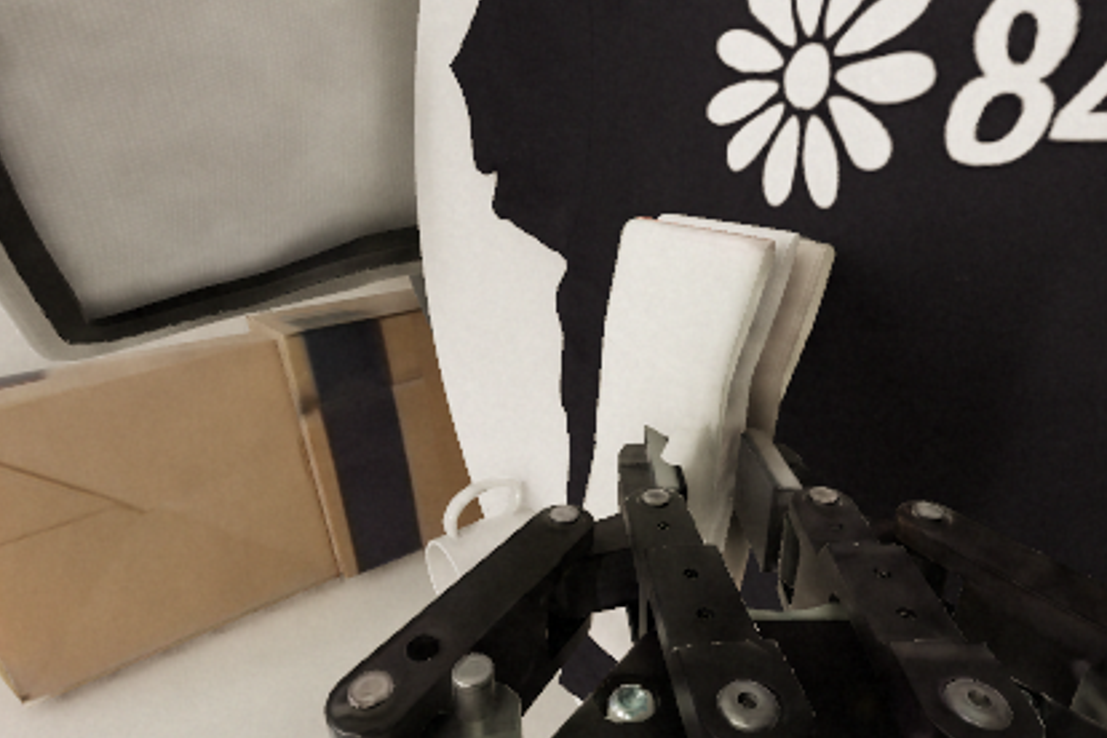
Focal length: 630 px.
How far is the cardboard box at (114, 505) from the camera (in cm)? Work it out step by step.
Physical size ≈ 55.5 cm
Edges: (56, 366), (174, 646)
Size in the image = √((174 − 56)² + (646 − 366)²) = 304 px
Depth = focal length × physical size / size in the image = 630 × 55.5 / 304 = 115.0 cm
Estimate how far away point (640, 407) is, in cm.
16.3
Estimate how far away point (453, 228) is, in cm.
57.4
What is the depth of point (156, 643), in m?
1.187
